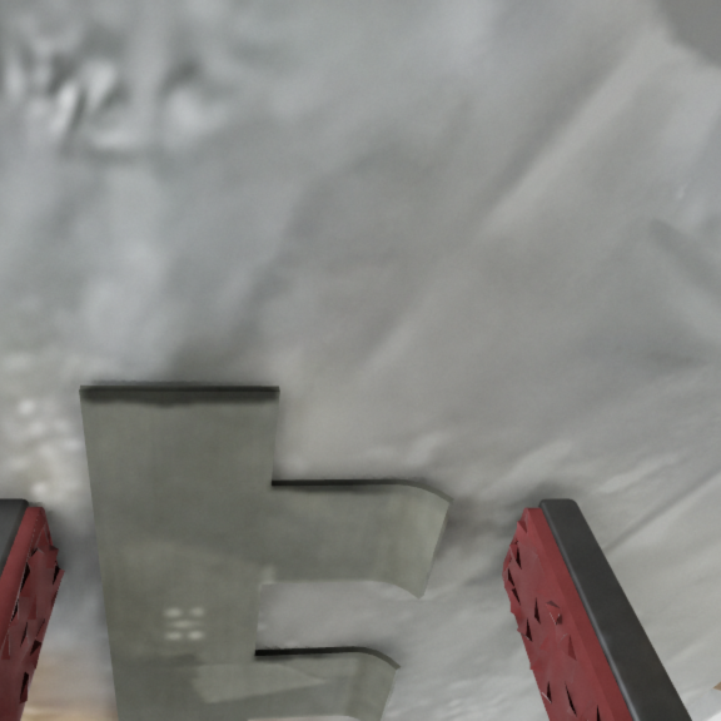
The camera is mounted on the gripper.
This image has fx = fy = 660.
left or right of the gripper, the surface at 644,122? Answer in a sentence.
Answer:
I'd say right.
Checking: how far is the surface at 715,304 from my camera right now? Answer in a sentence.
Answer:
The surface at 715,304 sits about 8.7 centimeters away.
Are my fingertips within 4 centimeters of the surface at 247,1?
Answer:
No.
Estimate the left/right move needed to align the gripper with the surface at 715,304. Tell me briefly.
Answer:
5.6 centimeters right, roughly.
